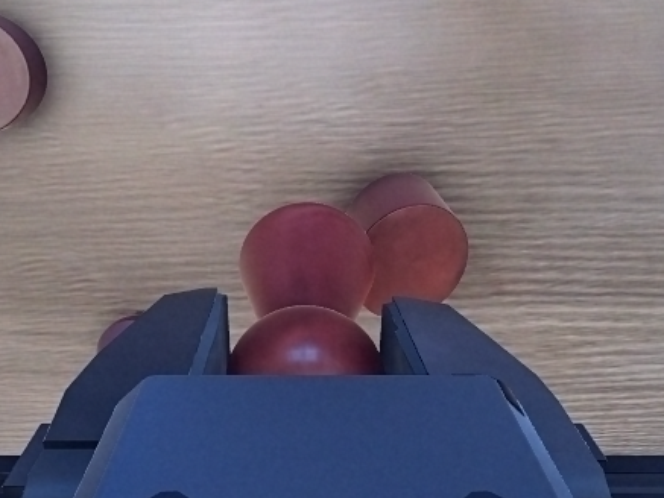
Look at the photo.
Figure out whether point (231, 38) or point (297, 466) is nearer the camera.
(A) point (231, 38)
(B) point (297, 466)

(B) point (297, 466)

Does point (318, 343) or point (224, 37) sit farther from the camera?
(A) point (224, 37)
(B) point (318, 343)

(A) point (224, 37)

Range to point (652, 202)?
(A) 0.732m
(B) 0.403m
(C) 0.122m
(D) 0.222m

(D) 0.222m

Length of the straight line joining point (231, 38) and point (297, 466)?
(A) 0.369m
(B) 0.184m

(B) 0.184m

